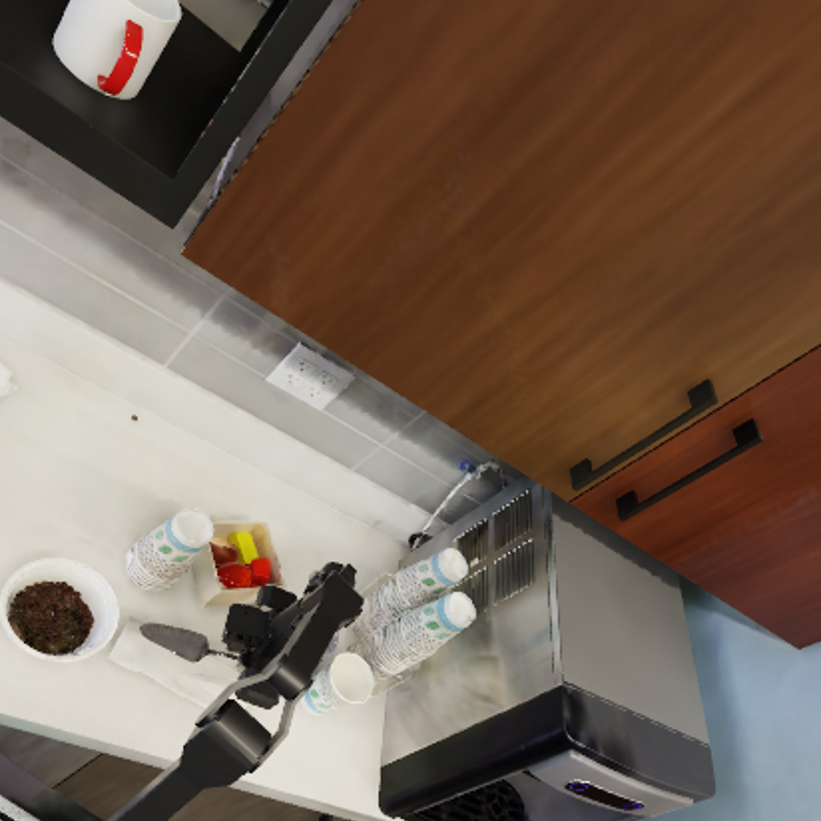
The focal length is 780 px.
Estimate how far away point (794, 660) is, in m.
1.419
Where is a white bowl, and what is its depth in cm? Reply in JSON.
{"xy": [102, 608], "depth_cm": 114.2}
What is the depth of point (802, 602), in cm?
129.6
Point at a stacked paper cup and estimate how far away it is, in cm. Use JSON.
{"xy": [419, 634], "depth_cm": 132.2}
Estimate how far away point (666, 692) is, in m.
1.325
